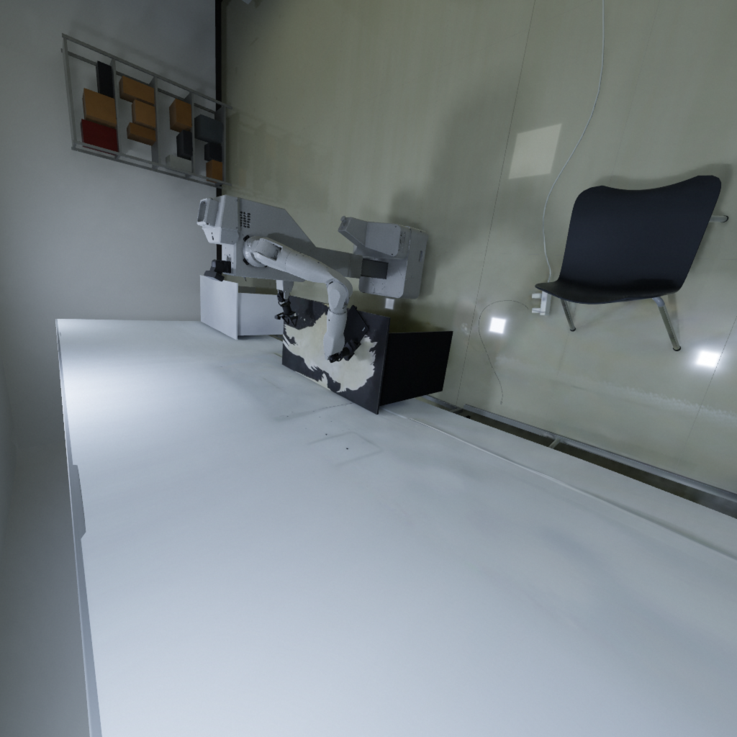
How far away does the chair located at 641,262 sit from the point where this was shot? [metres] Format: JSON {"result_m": 1.27}
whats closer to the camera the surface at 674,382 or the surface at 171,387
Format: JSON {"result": "surface at 674,382"}
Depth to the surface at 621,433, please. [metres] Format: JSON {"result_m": 1.74}
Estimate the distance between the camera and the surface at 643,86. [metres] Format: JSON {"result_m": 1.55}
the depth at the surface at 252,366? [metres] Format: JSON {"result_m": 2.69}
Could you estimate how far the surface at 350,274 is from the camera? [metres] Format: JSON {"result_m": 2.25}
